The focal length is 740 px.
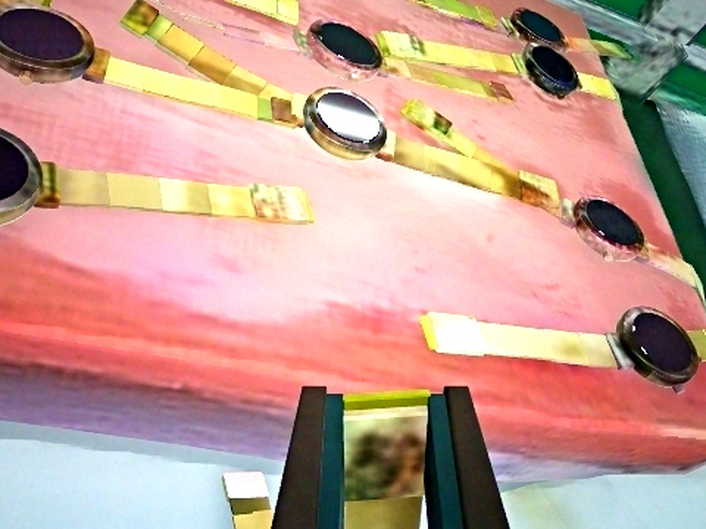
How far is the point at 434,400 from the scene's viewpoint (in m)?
0.127

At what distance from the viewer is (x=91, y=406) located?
248mm

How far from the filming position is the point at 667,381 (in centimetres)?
31.1

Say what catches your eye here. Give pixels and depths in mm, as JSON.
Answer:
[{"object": "round watch", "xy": [344, 112], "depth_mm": 324}]

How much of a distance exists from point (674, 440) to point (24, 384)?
0.253 meters

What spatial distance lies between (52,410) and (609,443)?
0.701 feet

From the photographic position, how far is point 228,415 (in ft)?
0.850

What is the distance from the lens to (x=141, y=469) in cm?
27.2

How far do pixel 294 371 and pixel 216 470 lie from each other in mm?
64

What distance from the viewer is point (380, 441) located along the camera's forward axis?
13.0cm

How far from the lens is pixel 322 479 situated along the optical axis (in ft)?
0.368

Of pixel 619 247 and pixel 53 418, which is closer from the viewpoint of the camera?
pixel 53 418

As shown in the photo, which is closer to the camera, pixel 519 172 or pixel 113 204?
pixel 113 204

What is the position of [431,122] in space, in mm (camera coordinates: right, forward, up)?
(38, 357, 69)

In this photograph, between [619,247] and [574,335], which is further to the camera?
[619,247]

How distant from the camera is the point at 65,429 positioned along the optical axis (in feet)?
0.881

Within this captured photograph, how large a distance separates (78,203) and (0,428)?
0.085 m

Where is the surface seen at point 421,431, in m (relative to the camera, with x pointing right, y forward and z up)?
(0.012, 0.130, -0.029)
